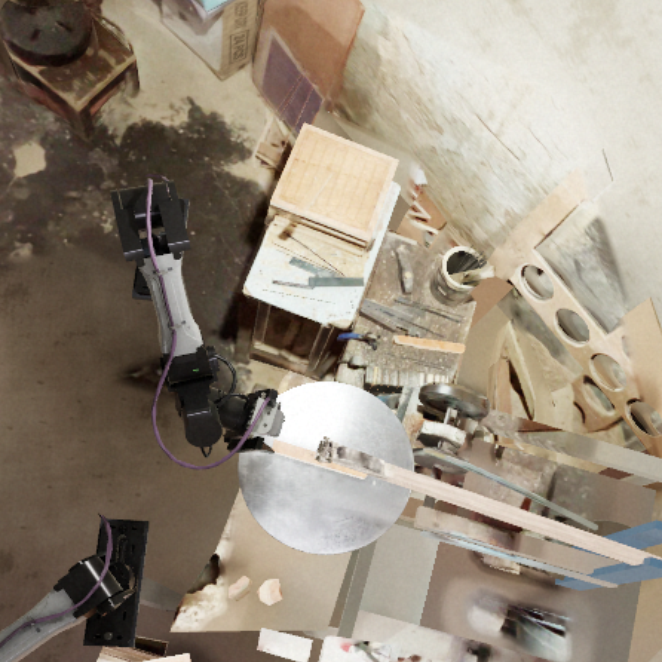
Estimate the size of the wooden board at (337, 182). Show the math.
Physical size ≈ 23.7 cm
Edges: (286, 163), (384, 200)
Size in pixels = sqrt((384 - 286)^2 + (200 - 163)^2) = 105 px
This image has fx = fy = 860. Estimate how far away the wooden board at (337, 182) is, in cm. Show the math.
Distance = focal length * physical size / size in pixels = 860 * 23.7 / 105 = 194.1 cm
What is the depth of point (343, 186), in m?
1.989
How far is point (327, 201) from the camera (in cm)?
197.0
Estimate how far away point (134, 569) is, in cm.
146.1
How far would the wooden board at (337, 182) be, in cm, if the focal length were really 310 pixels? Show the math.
Distance = focal length * physical size / size in pixels = 310 * 23.7 / 105 = 70.0 cm
